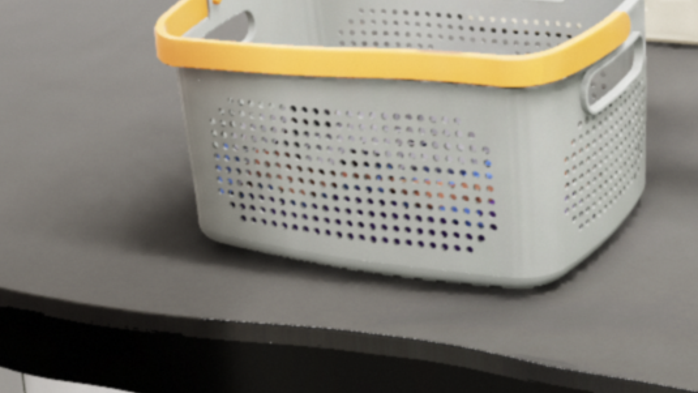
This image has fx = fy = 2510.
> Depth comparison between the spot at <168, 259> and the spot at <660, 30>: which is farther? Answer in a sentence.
The spot at <660, 30> lies farther out.
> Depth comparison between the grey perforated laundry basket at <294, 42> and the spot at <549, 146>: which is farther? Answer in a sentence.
The grey perforated laundry basket at <294, 42> lies farther out.
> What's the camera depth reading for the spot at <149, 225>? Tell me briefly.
215 centimetres or so.
